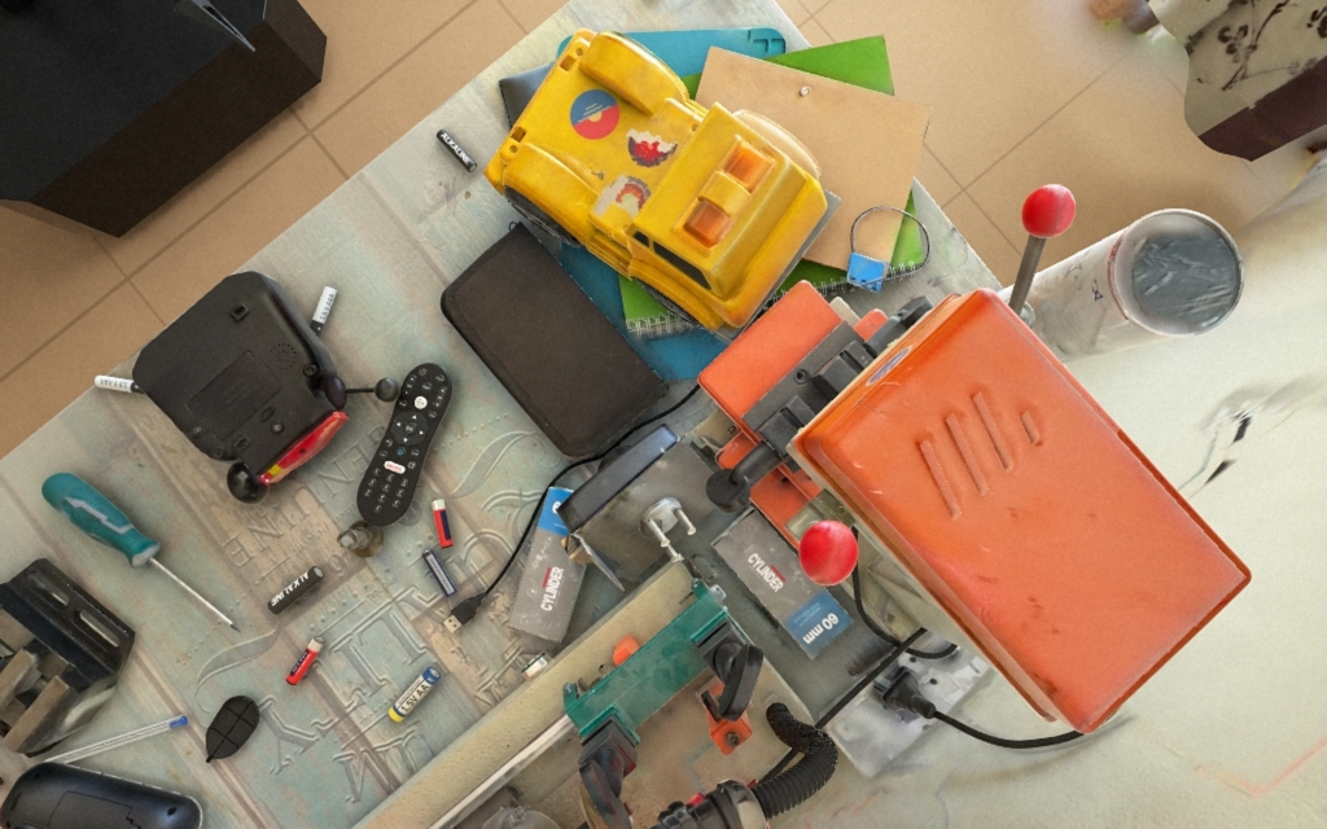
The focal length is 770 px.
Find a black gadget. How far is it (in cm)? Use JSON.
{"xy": [226, 377], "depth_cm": 62.8}
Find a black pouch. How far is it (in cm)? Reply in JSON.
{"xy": [511, 295], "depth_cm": 64.4}
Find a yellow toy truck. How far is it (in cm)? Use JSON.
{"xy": [722, 246], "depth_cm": 51.9}
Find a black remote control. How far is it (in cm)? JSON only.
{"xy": [420, 395], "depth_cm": 65.0}
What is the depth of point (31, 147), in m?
1.244
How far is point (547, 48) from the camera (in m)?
0.688
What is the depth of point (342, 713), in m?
0.656
